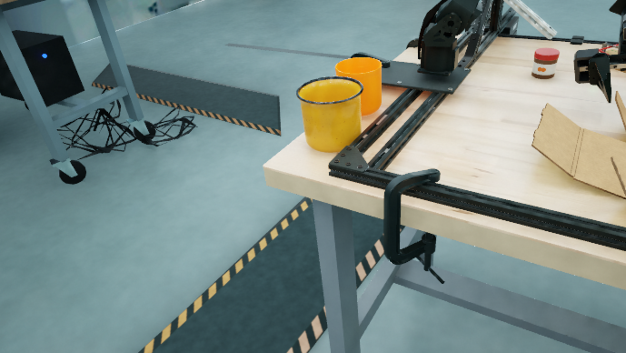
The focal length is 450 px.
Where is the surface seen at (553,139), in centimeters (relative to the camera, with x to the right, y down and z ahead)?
(34.9, -5.3, 64.7)

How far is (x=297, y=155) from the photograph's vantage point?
762 mm

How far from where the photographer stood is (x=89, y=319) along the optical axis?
1594 millimetres

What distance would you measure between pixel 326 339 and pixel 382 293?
1.215ft

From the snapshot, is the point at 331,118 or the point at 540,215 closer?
the point at 540,215

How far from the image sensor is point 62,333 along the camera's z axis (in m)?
1.55

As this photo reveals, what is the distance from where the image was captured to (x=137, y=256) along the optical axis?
1.85 m

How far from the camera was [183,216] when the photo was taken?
2044 mm

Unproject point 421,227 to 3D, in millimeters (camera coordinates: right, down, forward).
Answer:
(151, 72, 628)

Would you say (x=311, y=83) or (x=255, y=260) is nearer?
(x=311, y=83)

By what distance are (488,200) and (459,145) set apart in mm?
174

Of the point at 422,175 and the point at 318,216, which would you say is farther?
the point at 318,216

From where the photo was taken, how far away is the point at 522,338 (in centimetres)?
135.8

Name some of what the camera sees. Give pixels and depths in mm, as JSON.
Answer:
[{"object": "jar", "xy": [546, 60], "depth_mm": 896}, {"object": "yellow mug", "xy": [322, 106], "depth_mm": 703}, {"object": "mailer box", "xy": [597, 166], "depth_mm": 631}]

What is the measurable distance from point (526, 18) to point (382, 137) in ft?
2.03

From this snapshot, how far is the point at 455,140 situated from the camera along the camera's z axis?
0.75m

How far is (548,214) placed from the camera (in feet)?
1.81

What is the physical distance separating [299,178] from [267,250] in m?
1.12
